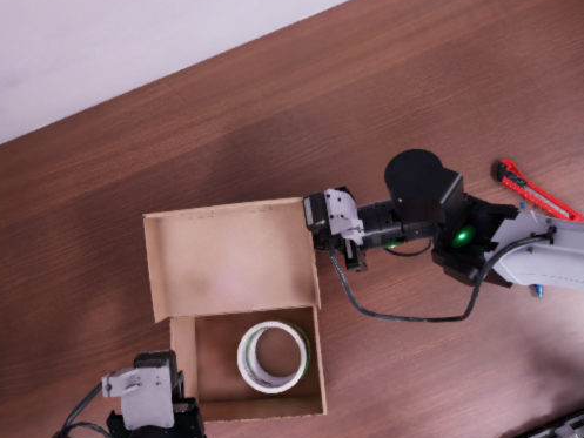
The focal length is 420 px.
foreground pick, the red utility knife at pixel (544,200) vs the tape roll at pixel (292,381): The tape roll.
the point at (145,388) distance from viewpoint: 16.6 inches.
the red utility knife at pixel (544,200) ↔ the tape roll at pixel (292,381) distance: 18.5 inches.
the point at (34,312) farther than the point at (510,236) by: 9.3 inches.
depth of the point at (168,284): 20.8 inches.
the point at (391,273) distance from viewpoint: 25.3 inches.
